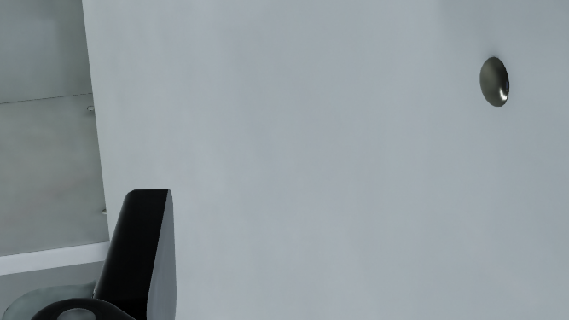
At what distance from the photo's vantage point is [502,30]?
6.17 inches

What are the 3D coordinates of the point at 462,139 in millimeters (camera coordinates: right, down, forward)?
(32, -4, 176)

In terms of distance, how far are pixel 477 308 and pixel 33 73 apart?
36.21 inches

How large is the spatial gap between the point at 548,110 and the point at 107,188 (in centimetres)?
62.8

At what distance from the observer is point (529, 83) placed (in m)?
0.15

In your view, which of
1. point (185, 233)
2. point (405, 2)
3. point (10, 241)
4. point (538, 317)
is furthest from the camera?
point (10, 241)

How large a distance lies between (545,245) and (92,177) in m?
0.78

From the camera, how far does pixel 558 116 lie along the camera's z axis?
146mm

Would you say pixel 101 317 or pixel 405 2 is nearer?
pixel 101 317

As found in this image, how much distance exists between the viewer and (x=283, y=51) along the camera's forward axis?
0.879 ft

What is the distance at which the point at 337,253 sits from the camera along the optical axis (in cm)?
25.3

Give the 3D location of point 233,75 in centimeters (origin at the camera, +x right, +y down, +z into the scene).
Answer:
(-1.7, -2.8, 32.4)

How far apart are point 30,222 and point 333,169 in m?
0.64

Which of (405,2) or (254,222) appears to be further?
(254,222)

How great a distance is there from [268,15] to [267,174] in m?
0.05

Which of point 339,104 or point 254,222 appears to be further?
point 254,222

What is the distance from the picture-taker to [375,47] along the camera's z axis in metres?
0.21

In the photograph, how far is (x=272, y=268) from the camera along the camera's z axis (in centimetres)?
31.8

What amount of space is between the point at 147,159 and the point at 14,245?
0.32m

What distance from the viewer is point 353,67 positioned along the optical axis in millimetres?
221

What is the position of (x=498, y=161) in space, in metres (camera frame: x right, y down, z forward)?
(0.036, 0.000, 0.165)

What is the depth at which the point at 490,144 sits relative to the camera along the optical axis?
0.17m

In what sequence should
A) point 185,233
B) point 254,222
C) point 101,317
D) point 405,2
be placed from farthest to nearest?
point 185,233
point 254,222
point 405,2
point 101,317
